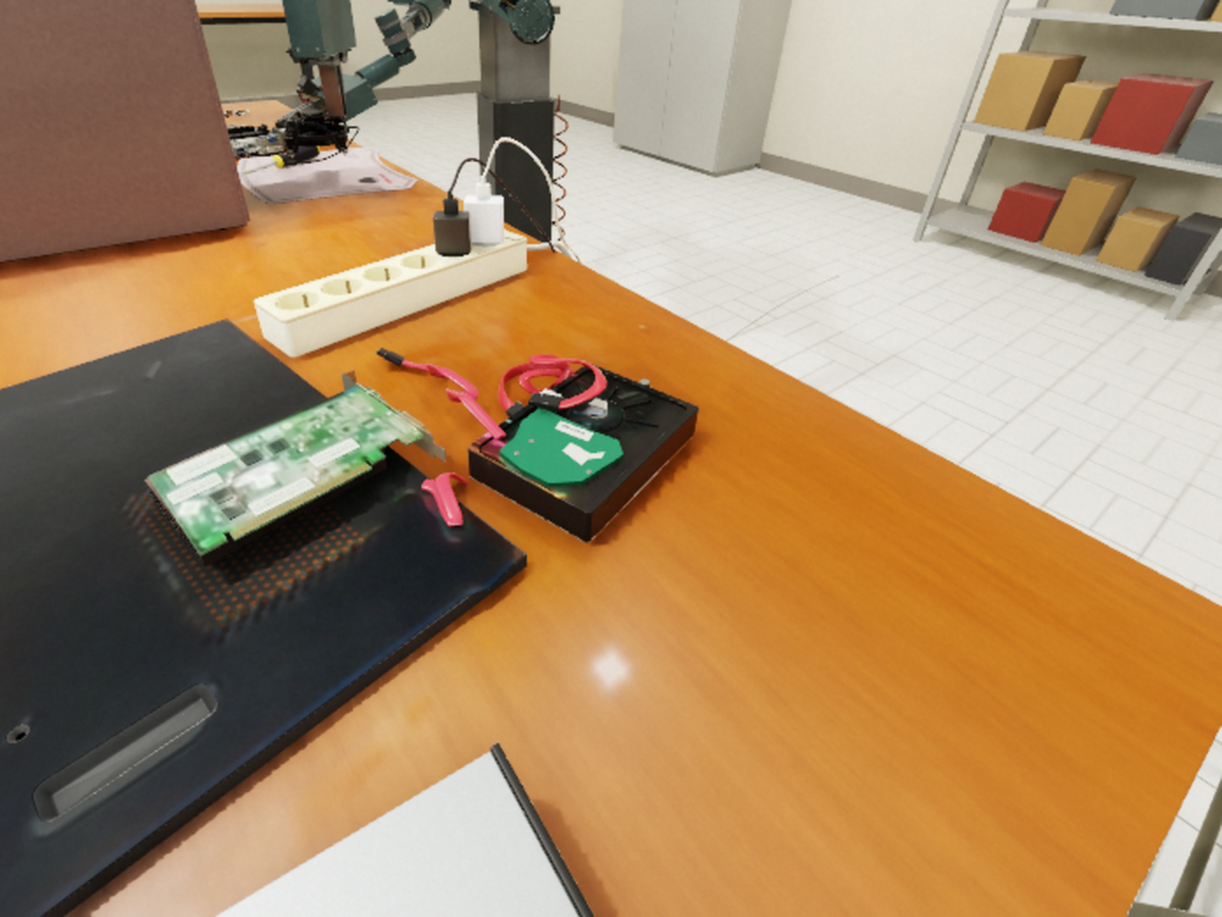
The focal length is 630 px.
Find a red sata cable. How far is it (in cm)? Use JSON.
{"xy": [464, 396], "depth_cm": 44.5}
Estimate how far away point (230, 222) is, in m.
0.80
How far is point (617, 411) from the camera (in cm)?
46.5
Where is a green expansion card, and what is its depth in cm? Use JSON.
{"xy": [197, 490], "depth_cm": 37.0}
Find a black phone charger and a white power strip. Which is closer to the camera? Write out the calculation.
Black phone charger: pixel (459, 234), depth ≈ 65.5 cm
White power strip: pixel (301, 324), depth ≈ 55.0 cm
Depths: 55.0 < 65.5
Closer: white power strip
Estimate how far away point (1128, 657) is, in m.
0.34
